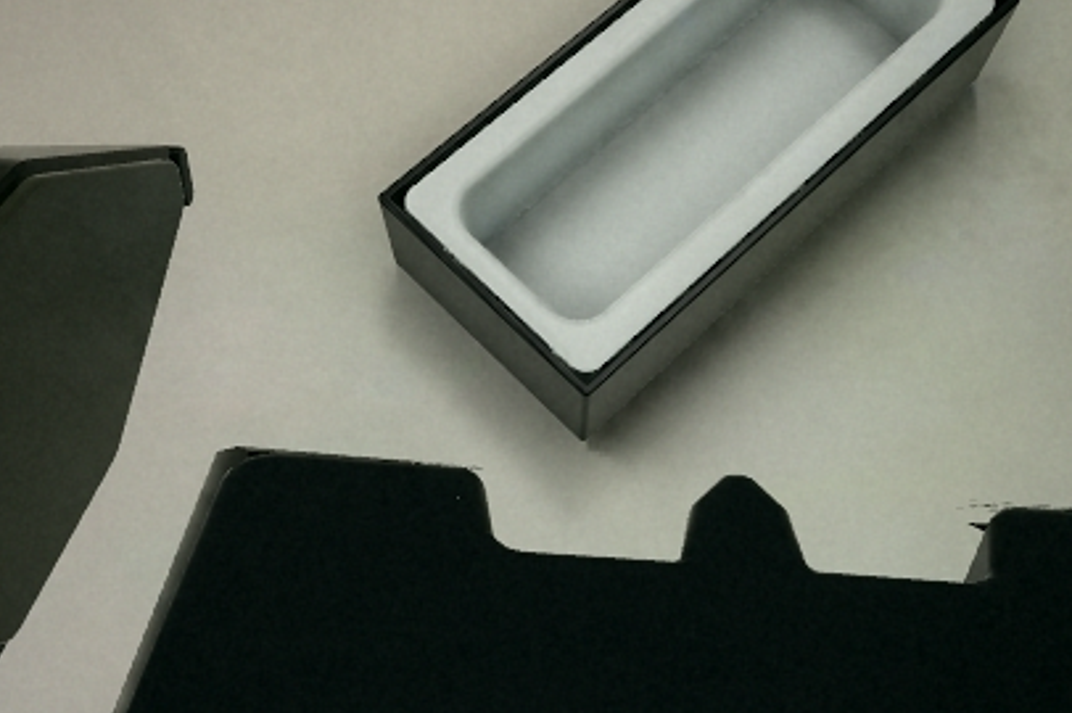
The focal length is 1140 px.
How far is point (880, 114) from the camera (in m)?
0.186
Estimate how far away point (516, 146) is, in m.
0.182
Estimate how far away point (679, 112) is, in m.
0.204
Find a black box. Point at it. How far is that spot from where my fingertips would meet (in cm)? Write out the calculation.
Where the fingertips would meet: pixel (643, 205), depth ≈ 11.5 cm
Black box: pixel (767, 99), depth ≈ 20.6 cm
Forward = object depth - fingertip depth = 20.6 - 11.5 = 9.1 cm
Right of the fingertips ≈ 2.6 cm
Down from the fingertips ≈ -4.3 cm
Straight-line distance = sqrt(forward^2 + right^2 + down^2) = sqrt(9.1^2 + 2.6^2 + (-4.3)^2) = 10.4 cm
